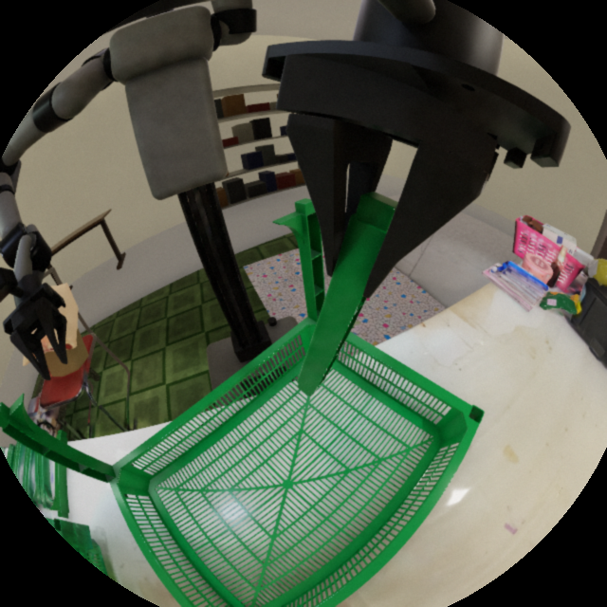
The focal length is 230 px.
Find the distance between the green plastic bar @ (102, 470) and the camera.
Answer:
5.5 inches
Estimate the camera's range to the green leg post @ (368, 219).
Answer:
3.6 inches
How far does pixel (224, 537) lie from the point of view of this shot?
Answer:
6.0 inches
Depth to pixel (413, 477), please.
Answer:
7.4 inches
